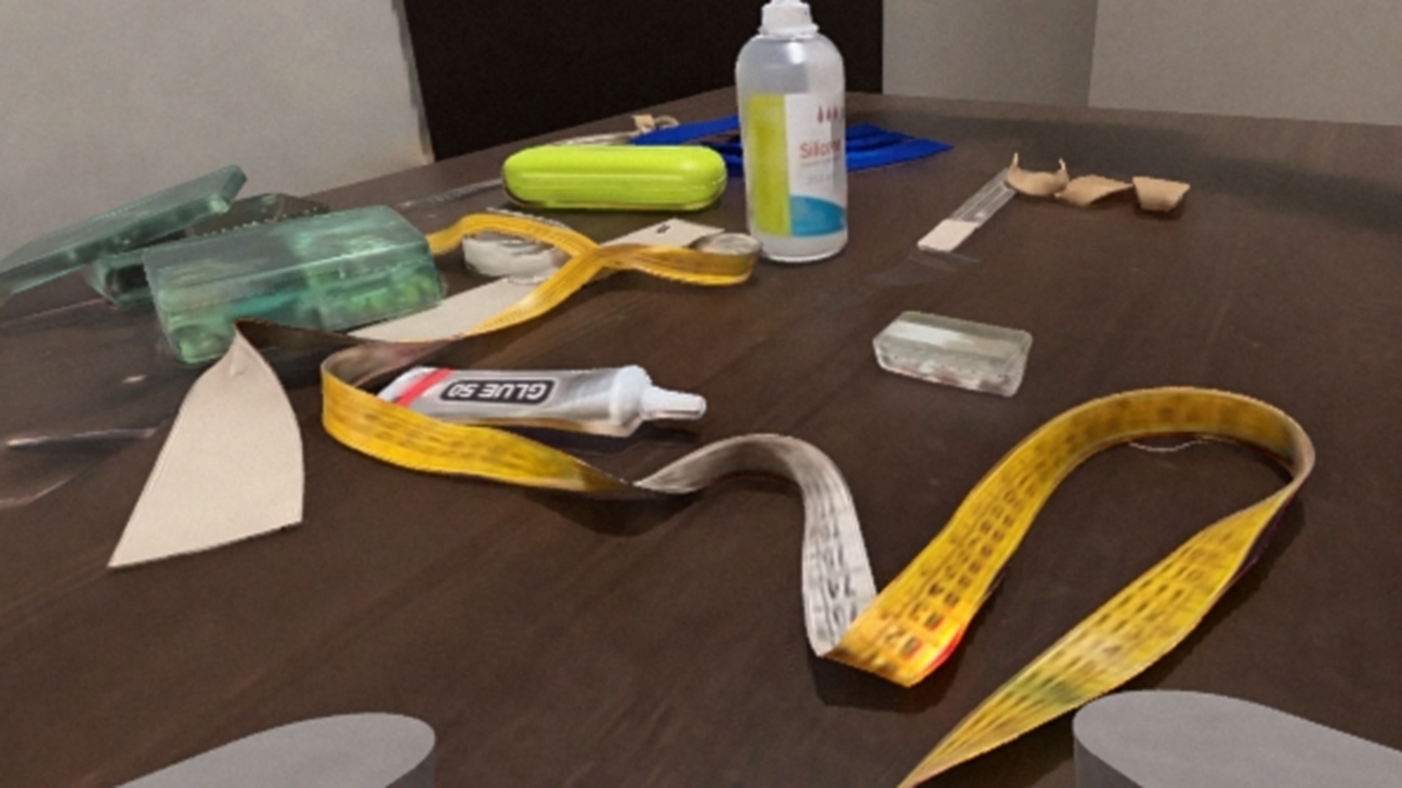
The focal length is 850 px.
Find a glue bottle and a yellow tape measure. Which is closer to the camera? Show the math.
Glue bottle: pixel (806, 182), depth ≈ 46.2 cm
Yellow tape measure: pixel (1145, 619), depth ≈ 21.3 cm
Comparison: 21.3 < 46.2
Closer to the camera: yellow tape measure
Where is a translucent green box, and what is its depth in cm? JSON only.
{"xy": [343, 246], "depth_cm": 41.6}
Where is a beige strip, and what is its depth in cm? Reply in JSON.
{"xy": [239, 425], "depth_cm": 31.7}
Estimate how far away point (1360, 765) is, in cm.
6.2
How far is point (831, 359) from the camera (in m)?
0.364
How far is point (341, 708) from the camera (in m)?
0.202
